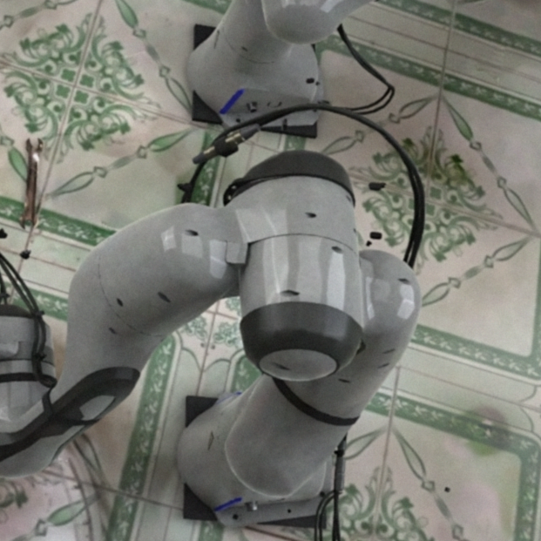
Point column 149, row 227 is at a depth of 1105 millimetres.
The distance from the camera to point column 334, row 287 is 1078 millimetres.
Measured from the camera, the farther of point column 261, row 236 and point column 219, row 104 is point column 219, row 104.
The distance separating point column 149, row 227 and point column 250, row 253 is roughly 94 millimetres.
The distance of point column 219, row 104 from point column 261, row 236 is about 821 millimetres.
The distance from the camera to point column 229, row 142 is 1150 millimetres.
